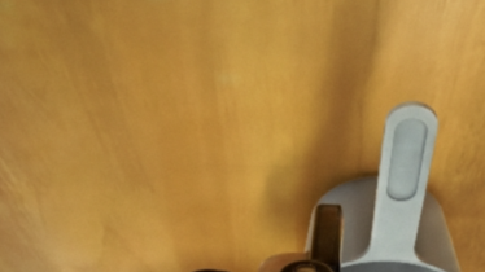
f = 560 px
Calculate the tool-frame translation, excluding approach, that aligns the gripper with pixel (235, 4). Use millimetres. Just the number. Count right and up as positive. -70, 62
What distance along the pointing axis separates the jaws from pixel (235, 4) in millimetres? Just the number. 78
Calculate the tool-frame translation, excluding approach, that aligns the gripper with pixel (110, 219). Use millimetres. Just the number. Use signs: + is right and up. -161, -66
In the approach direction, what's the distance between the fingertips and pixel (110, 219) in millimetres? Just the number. 145
